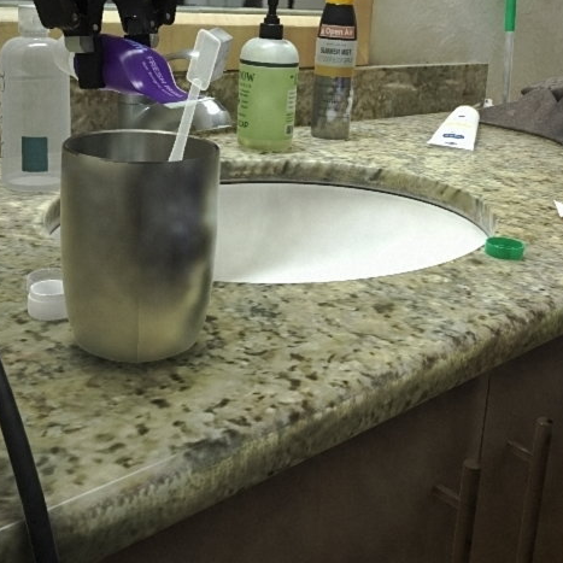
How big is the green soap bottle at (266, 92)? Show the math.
Physical size ~ 12.6 cm
Opposite edges: (262, 150), (271, 39)
Size in pixels = sqrt((271 - 262)**2 + (150 - 39)**2) = 111 px
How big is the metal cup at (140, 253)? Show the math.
Physical size ~ 13.0 cm
Opposite edges: (140, 130), (140, 361)
Size in pixels = 361 - 130 = 231 px
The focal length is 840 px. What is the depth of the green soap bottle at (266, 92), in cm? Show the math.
Depth = focal length * physical size / size in pixels = 840 * 12.6 / 111 = 95.4 cm
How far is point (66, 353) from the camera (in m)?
0.441
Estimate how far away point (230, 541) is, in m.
0.430
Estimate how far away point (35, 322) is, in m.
0.476
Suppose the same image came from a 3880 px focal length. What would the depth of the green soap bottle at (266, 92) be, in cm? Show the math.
Depth = focal length * physical size / size in pixels = 3880 * 12.6 / 111 = 440.4 cm
